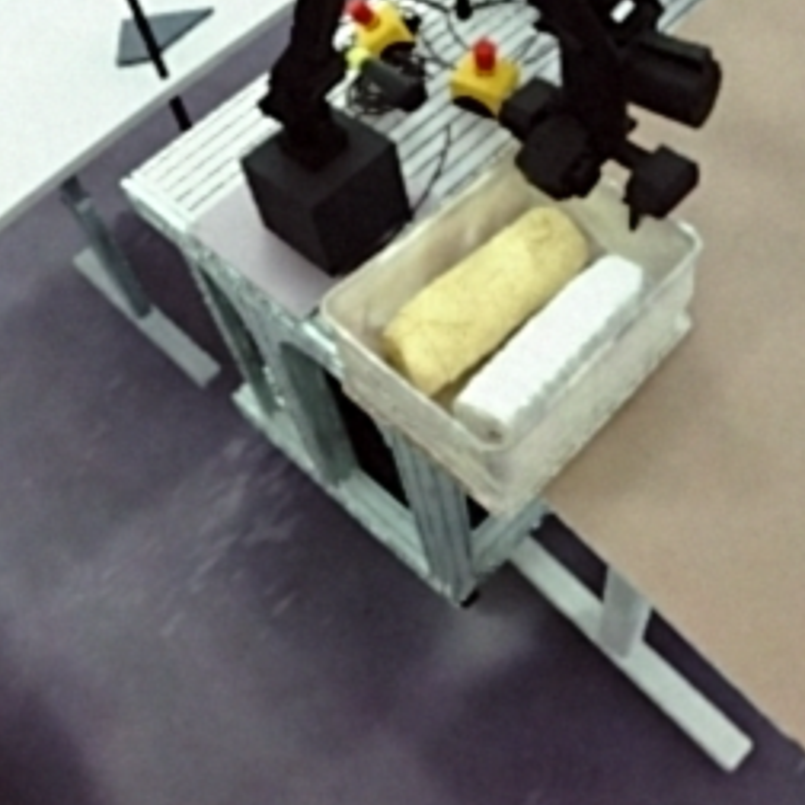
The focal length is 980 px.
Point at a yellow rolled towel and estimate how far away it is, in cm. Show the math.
Location: (423, 330)
Edge pixels: (399, 366), (574, 225)
Apparent size = sqrt((574 - 399)^2 + (366 - 225)^2) = 225 px
True size ≈ 21.5 cm
Distance from the camera = focal length * true size / apparent size = 980 * 21.5 / 225 = 93.6 cm
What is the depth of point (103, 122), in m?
1.555
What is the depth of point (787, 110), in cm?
104.0
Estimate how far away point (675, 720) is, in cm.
145.9
